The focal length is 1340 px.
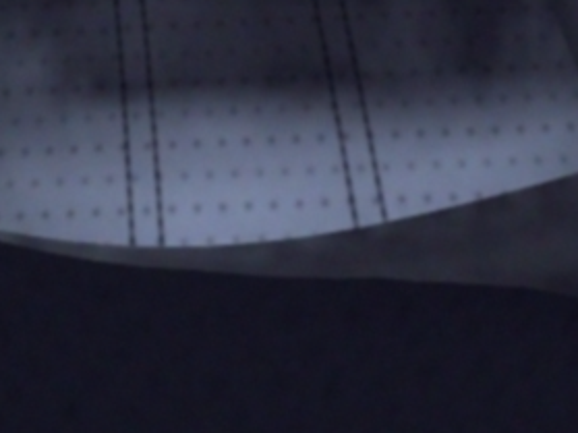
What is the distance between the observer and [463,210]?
2.0cm

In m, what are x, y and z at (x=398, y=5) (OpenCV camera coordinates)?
(0.010, -0.019, 0.120)

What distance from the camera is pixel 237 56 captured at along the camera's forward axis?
0.118 m

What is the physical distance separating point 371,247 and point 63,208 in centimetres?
9.3

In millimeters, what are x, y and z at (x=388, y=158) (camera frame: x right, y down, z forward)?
(8, -5, 112)

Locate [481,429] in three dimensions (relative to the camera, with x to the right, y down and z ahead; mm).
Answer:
(5, 5, 32)

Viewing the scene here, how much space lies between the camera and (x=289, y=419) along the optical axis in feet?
0.094

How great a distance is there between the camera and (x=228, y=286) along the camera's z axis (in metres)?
0.023

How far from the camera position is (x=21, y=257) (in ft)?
0.069

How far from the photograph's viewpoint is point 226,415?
2.8cm

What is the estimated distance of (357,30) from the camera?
0.119 meters

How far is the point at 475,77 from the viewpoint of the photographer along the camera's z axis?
0.380 ft

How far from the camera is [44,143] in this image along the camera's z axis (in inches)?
4.47
